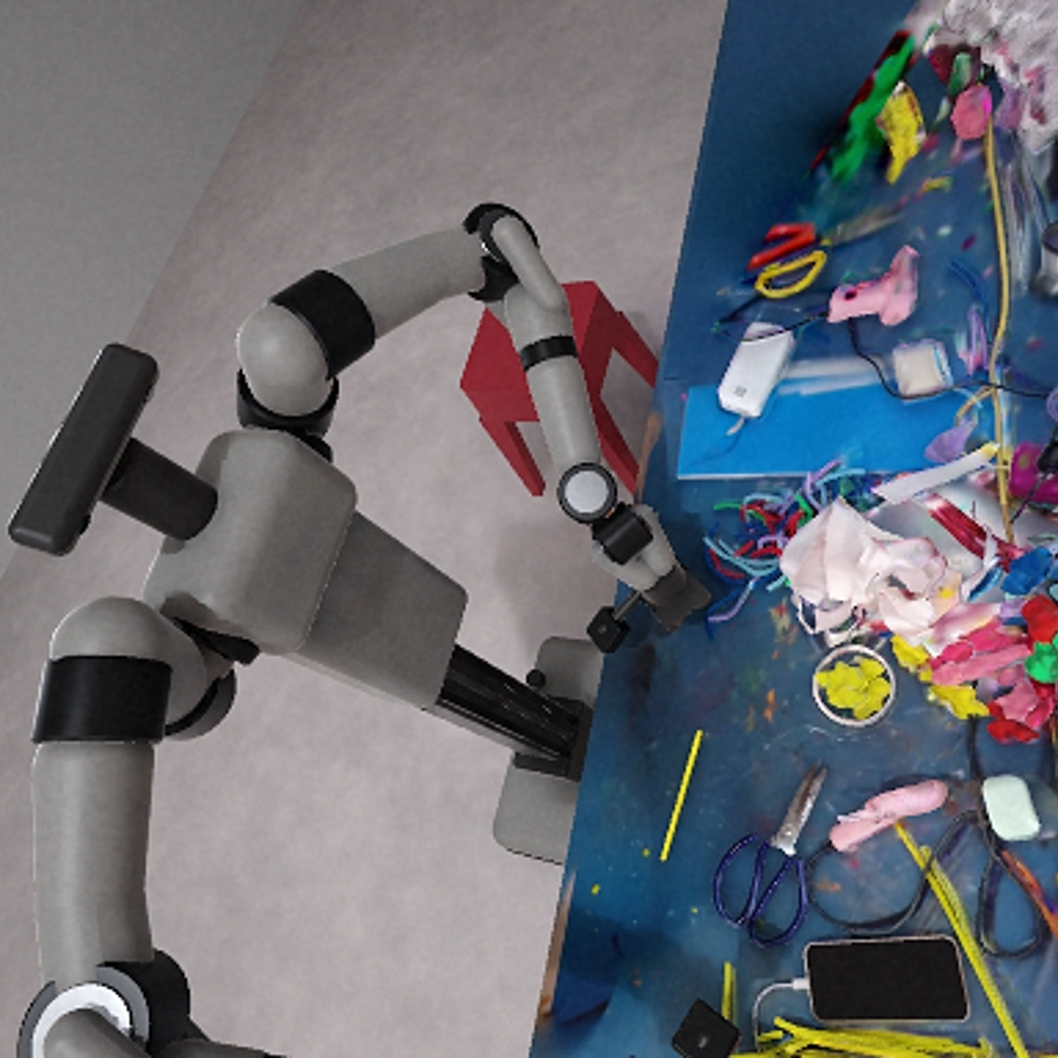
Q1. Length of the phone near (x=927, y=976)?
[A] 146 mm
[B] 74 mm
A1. A

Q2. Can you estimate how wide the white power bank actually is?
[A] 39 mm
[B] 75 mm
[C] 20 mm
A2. B

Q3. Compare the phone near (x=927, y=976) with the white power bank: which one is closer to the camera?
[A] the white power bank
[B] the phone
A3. B

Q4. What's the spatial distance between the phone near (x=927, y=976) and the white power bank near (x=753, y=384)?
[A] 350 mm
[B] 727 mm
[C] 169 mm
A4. B

